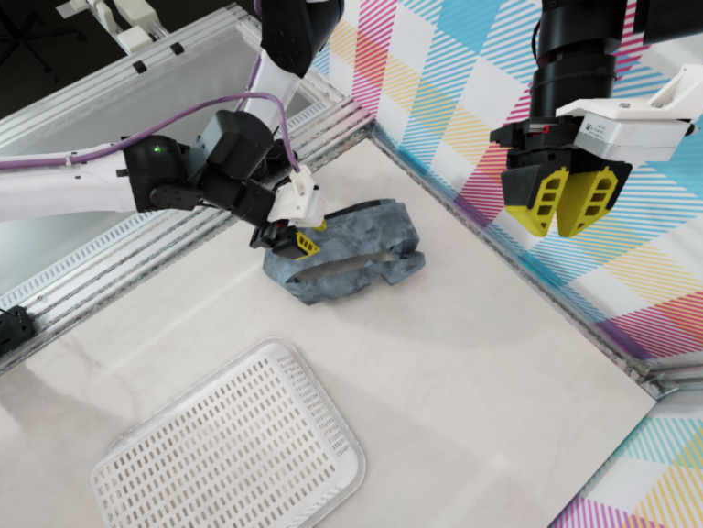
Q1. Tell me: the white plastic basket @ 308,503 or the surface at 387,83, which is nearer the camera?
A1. Checking the white plastic basket @ 308,503 against the surface at 387,83, the one with less depth is the white plastic basket @ 308,503.

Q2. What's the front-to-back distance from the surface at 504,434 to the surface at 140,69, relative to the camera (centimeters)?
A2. Relative to the surface at 504,434, the surface at 140,69 is further back by 24.2 cm.

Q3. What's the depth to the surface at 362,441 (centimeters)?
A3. Seen from the camera, the surface at 362,441 lies at a depth of 54.7 cm.

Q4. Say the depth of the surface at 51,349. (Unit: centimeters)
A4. The surface at 51,349 sits 54.6 cm from the camera.

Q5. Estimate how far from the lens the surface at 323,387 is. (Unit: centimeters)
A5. From where the picture was taken, the surface at 323,387 is about 57.2 cm away.

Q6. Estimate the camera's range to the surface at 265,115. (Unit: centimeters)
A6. Along the camera's viewing axis, the surface at 265,115 is 50.9 cm out.

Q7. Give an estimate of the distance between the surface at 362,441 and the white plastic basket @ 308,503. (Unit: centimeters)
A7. The vector from the surface at 362,441 to the white plastic basket @ 308,503 has a length of 14.6 cm.

